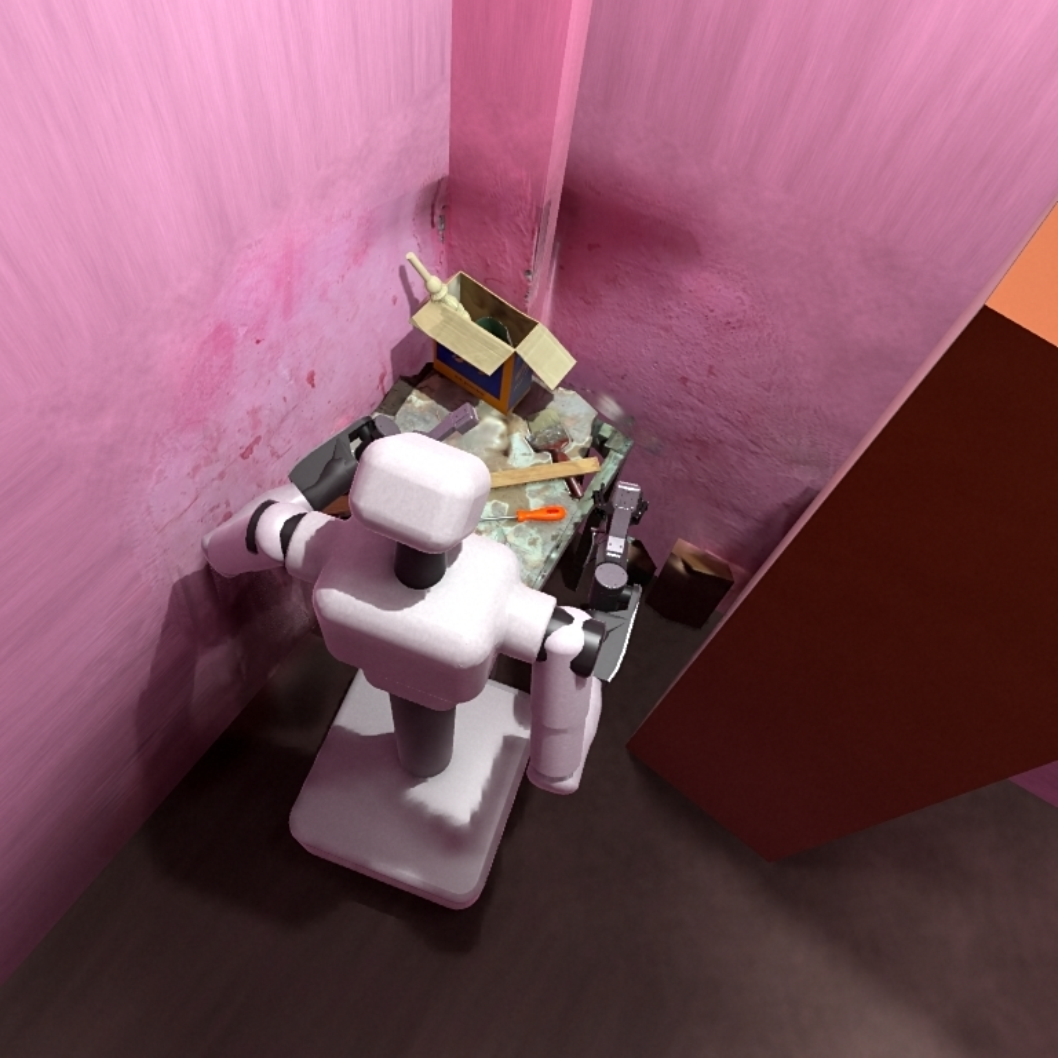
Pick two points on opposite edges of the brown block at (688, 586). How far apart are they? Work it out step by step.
Physical span ~ 18.3 cm
Edges: (660, 571), (719, 603)
Span in the image = sqrt((719 - 660)**2 + (603 - 571)**2) = 67 px
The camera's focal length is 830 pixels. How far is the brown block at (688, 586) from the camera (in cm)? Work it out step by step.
Depth = focal length * physical span / span in the image = 830 * 18.3 / 67 = 226.7 cm
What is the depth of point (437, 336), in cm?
171.7
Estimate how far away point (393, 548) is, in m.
1.145
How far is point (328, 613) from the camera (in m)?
1.114
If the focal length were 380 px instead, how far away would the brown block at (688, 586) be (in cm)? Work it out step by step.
Depth = focal length * physical span / span in the image = 380 * 18.3 / 67 = 103.8 cm
